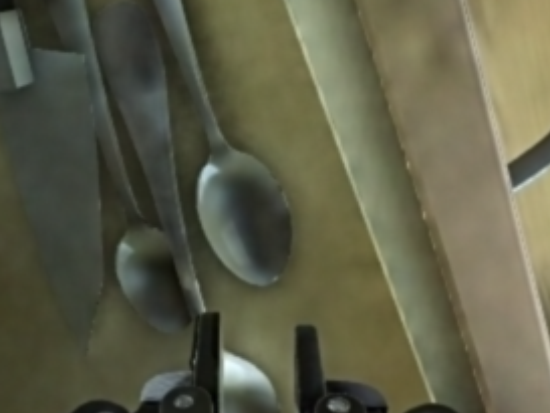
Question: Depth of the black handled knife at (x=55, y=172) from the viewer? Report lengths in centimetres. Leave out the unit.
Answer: 21.7

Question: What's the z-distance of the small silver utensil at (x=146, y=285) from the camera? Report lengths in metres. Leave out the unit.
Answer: 0.240

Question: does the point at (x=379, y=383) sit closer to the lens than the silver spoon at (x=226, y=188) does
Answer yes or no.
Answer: no

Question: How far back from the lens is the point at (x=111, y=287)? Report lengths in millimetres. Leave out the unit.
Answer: 243

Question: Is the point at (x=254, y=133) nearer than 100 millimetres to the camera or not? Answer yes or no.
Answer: no

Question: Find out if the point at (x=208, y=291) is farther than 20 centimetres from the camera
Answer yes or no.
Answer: yes

